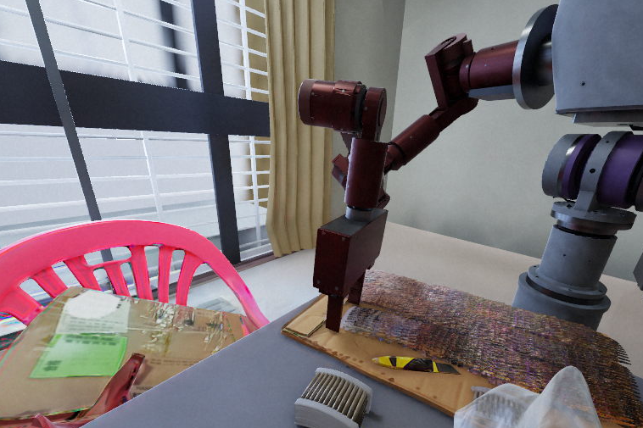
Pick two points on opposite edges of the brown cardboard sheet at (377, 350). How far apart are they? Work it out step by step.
Physical span ≈ 27.1 cm
Endpoints: (300, 312), (473, 398)
Span in the image = √((473 - 300)² + (398 - 312)²) = 193 px
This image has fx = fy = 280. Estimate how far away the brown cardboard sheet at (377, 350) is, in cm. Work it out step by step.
Depth = focal length × physical span / span in the image = 280 × 27.1 / 193 = 39.3 cm
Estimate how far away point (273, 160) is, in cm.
204.7
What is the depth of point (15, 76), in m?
1.120
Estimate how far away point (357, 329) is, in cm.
42.5
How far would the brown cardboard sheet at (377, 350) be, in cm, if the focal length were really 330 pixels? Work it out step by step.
Depth = focal length × physical span / span in the image = 330 × 27.1 / 193 = 46.3 cm
